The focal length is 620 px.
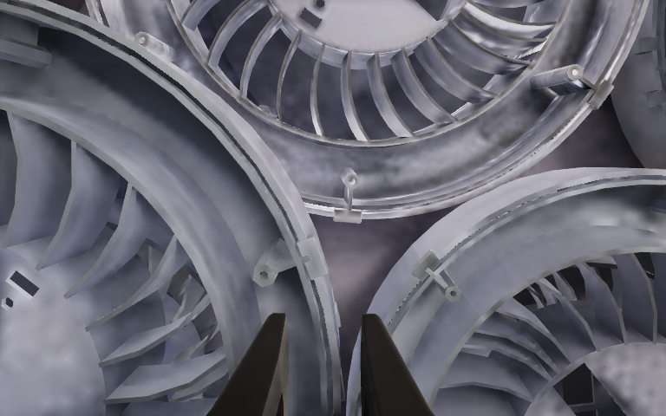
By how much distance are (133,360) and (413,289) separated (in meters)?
0.074

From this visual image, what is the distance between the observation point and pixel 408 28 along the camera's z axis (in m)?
0.172

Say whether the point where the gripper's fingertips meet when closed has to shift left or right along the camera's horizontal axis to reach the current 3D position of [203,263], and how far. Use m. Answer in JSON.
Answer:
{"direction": "left", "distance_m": 0.023}

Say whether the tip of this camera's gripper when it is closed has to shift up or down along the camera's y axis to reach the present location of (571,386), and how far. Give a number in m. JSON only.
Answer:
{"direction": "down", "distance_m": 0.049}

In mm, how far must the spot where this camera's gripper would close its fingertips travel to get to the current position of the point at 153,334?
38

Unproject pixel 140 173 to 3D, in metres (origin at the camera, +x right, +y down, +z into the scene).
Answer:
(-0.037, -0.007, 0.120)

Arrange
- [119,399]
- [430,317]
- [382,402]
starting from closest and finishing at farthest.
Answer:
[382,402] < [119,399] < [430,317]

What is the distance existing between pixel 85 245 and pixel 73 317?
0.79 inches

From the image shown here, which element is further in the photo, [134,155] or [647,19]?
[647,19]

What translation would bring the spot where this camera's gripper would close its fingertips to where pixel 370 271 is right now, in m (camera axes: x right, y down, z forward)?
(0.017, 0.001, 0.129)

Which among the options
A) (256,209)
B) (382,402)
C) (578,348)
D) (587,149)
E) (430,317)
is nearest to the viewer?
(382,402)

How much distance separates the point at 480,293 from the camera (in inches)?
6.94

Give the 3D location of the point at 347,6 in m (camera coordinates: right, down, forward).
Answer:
(0.004, -0.056, 0.171)

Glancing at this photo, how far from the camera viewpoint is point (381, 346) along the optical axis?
0.105 meters

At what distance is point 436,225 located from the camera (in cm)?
19.3

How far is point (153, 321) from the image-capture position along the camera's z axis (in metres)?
0.153

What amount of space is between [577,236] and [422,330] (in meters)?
0.055

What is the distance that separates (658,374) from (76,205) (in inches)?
5.95

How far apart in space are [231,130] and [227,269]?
0.034 m

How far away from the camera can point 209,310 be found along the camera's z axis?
0.756 feet

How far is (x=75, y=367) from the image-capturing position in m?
0.120

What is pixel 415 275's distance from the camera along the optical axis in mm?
162

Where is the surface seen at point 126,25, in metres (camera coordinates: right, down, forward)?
(-0.064, -0.057, 0.192)

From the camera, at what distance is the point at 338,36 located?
0.563 ft

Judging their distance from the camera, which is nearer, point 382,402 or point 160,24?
point 382,402

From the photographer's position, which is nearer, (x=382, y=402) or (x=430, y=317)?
(x=382, y=402)

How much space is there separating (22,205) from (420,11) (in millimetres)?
113
